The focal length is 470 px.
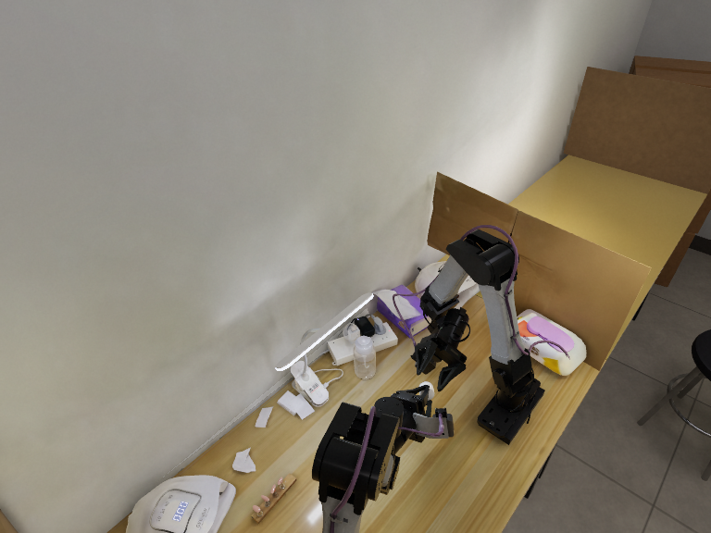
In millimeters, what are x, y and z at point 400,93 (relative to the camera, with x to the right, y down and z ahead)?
(107, -410, 1111)

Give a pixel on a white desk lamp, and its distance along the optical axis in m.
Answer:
(318, 393), 1.180 m

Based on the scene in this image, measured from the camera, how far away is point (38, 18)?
1.753ft

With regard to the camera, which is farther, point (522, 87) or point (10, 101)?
point (522, 87)

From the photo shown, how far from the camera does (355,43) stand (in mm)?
933

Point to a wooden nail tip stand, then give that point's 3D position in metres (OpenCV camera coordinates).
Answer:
(289, 484), at (-0.144, 0.474, 1.017)

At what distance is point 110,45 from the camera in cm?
60.1

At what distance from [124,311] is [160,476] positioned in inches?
17.62

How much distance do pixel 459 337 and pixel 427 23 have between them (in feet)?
2.44

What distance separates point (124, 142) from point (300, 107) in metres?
0.34

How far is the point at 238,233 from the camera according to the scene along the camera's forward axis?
2.950 ft

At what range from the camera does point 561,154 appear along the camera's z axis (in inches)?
90.84

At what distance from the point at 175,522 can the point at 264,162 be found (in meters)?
0.69

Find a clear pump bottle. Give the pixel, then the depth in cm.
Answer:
[364, 368], 121.1 cm

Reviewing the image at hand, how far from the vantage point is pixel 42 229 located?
62.8 cm

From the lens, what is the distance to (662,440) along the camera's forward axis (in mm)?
1885

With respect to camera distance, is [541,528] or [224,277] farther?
[541,528]

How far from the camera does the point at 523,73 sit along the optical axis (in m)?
1.59

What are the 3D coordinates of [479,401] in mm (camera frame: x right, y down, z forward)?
(312, 340, 1181)

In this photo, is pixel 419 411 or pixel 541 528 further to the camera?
pixel 541 528
